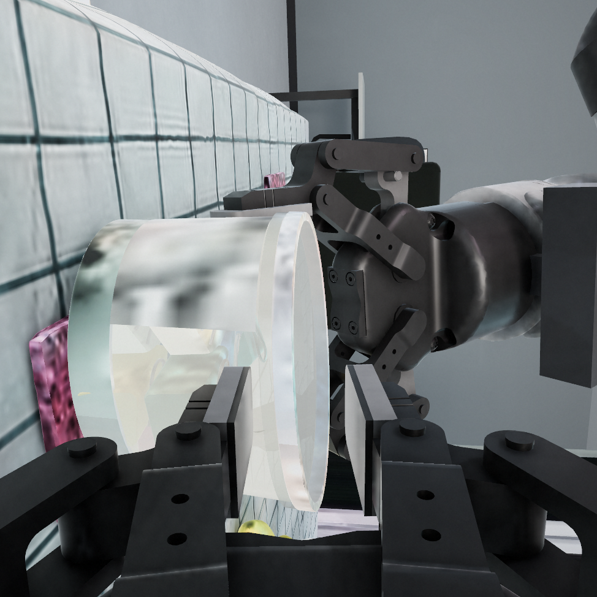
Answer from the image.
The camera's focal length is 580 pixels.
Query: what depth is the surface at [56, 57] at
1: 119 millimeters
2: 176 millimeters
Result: 2
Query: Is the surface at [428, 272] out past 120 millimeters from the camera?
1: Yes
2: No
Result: 1
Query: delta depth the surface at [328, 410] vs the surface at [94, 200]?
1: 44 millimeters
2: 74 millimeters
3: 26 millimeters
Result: 1
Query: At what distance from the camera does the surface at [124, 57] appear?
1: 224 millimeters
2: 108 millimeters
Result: 1
